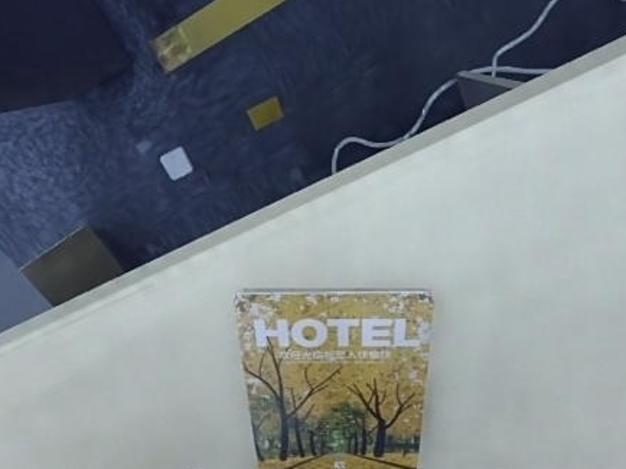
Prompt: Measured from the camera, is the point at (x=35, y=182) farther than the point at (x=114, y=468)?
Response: Yep.

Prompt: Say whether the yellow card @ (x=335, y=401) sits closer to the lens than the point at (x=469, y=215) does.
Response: Nope.

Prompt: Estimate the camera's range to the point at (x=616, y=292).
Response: 4.3 inches.

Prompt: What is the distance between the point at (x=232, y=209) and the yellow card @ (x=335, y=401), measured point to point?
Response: 31.3 inches.

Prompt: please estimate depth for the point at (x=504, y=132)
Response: 3.8 inches.

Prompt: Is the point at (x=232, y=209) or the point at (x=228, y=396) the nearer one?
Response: The point at (x=228, y=396).

